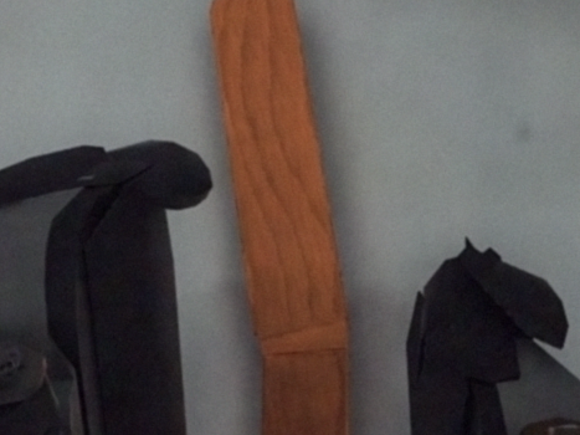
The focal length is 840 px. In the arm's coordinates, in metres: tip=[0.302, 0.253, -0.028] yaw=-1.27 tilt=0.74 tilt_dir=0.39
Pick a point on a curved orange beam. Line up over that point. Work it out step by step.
Curved orange beam: pixel (273, 210)
Spot straight below the gripper: (313, 322)
Error right in the picture ≈ -0.006 m
Error up in the picture ≈ 0.019 m
Picture right, in the arm's axes = (cos(yaw), sin(yaw)) = (cos(-1.27), sin(-1.27)) = (0.296, -0.955)
Picture up, in the arm's axes = (-sin(yaw), cos(yaw)) = (0.955, 0.296)
Move = error right × picture right + error up × picture up = -0.006 × (0.296, -0.955) + 0.019 × (0.955, 0.296) = (0.016, 0.011) m
New position = tip + move = (0.302, 0.253) + (0.016, 0.011) = (0.318, 0.264) m
Distance to move = √(0.016² + 0.011²) = 0.019 m
Lined up already (within 0.02 m)? 0.019 < 0.02, so yes
